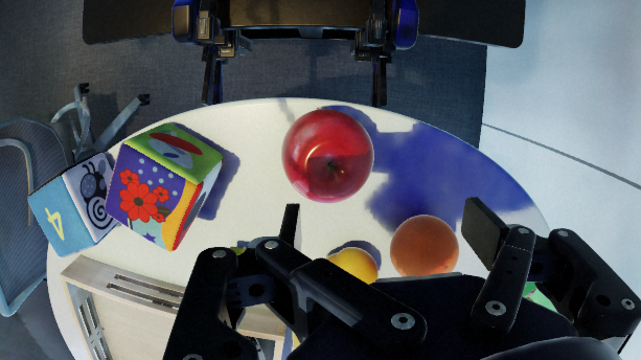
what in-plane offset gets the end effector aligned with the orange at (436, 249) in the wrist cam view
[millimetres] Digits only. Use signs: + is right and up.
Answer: (+69, -80)
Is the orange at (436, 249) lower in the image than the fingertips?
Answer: yes
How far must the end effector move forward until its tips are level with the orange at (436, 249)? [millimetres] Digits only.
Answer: 76
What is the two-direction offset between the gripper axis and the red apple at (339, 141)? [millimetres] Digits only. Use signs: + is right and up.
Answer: (-20, +19)
